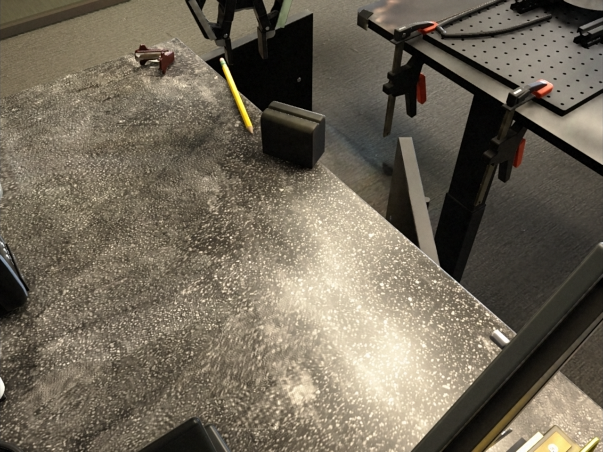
Could you estimate how far the yellow pencil near x=225, y=70 is from the camera?
A. 82.3 centimetres
B. 176.5 centimetres

A

What depth would a depth sensor at the camera report for the surface at x=281, y=223?
A. 192.1 centimetres
B. 62.7 centimetres
C. 109.8 centimetres

B

Of the black block near x=305, y=137 and the dark red staple remover near x=147, y=55, which has the smaller depth?
A. the dark red staple remover
B. the black block

B

